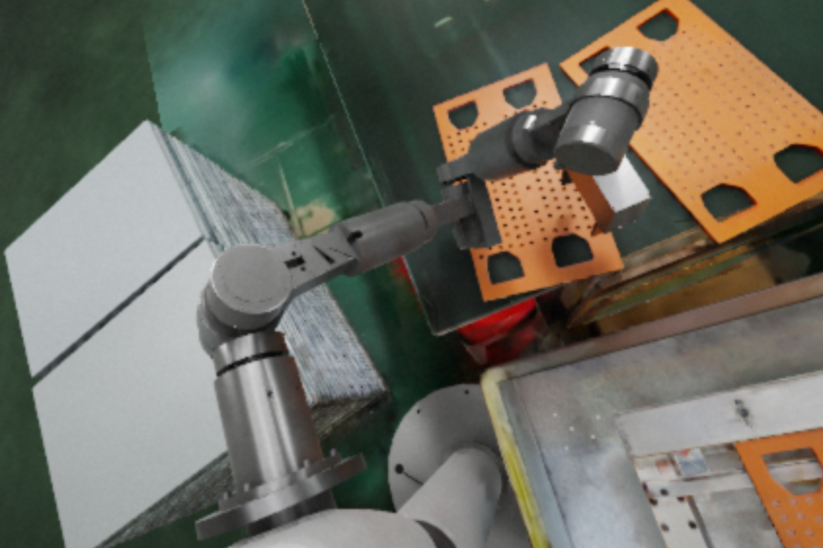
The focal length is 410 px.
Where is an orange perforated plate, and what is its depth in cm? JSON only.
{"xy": [695, 131], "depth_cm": 71.3}
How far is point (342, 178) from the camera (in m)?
1.893
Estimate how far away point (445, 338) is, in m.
1.562
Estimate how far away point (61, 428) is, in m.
1.042
